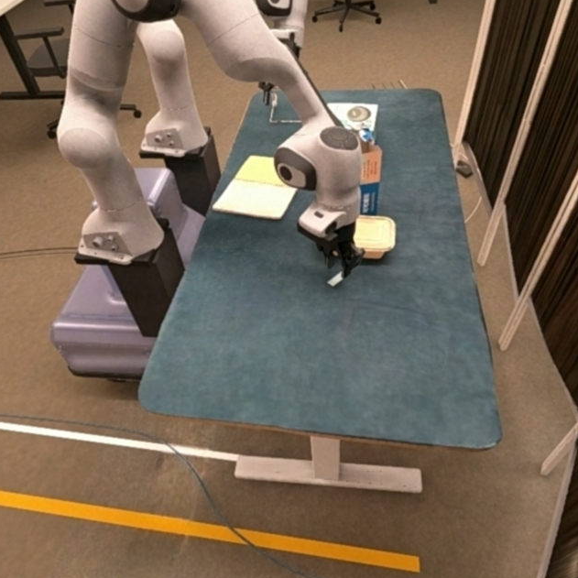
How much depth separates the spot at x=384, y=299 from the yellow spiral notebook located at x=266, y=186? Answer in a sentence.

In this image, the yellow spiral notebook located at x=266, y=186 is behind the spot at x=384, y=299 by roughly 1.0 ft.

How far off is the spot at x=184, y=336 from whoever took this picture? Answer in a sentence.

The distance from the camera to the spot at x=184, y=336 is 3.4 ft.

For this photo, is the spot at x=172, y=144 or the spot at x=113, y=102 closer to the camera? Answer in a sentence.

Comparing how far the spot at x=172, y=144 and the spot at x=113, y=102 are from the camera, the nearer is the spot at x=113, y=102.

